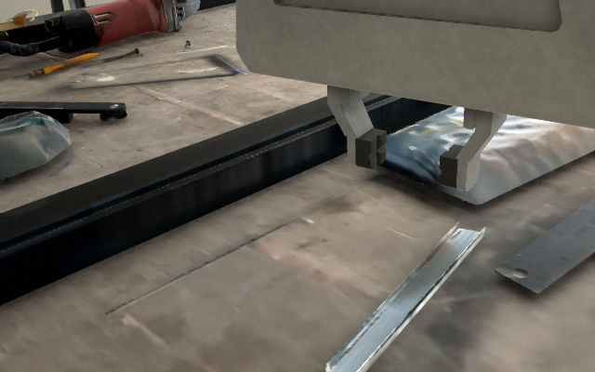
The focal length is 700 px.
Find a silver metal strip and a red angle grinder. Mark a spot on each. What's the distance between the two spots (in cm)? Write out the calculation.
Silver metal strip: at (367, 345), depth ≈ 36.3 cm
Red angle grinder: at (82, 33), depth ≈ 93.1 cm
Gap in the image plane ≈ 43.3 cm
Depth gap = 93.1 − 36.3 = 56.8 cm
Distance = √(gap in the image plane² + depth gap²) = √(43.3² + 56.8²) = 71.4 cm
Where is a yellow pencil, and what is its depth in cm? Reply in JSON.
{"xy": [66, 62], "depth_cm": 88.5}
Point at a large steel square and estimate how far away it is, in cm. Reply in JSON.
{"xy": [548, 251], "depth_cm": 42.9}
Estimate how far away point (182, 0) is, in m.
1.03
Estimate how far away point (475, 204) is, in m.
0.49
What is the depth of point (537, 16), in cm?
28.5
